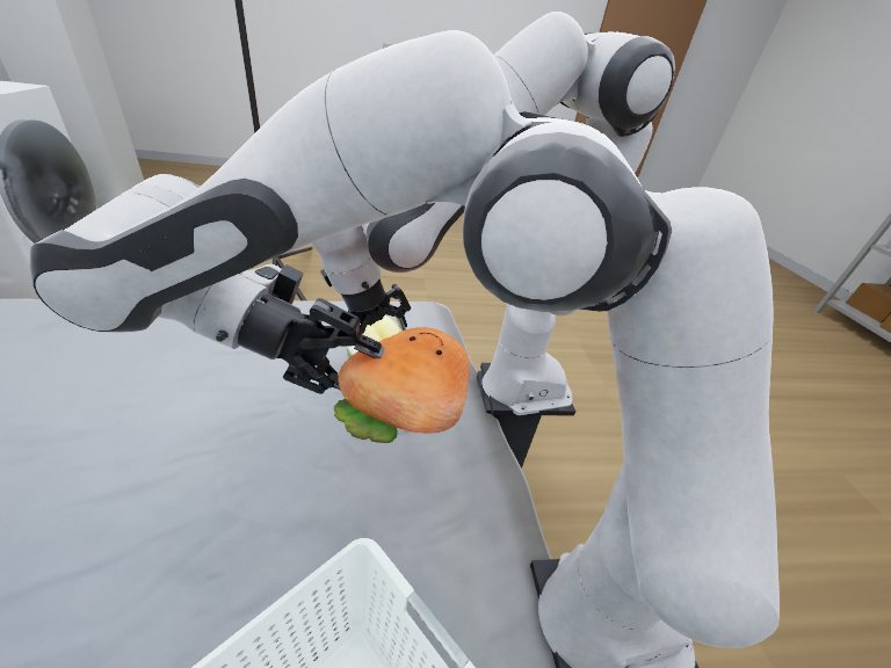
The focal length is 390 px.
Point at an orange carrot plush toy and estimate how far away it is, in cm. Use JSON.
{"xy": [376, 394], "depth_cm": 47.7}
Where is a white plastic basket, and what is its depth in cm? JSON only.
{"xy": [372, 641], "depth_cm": 53.4}
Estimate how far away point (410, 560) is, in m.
0.64
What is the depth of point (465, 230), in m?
0.23
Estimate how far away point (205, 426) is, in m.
0.80
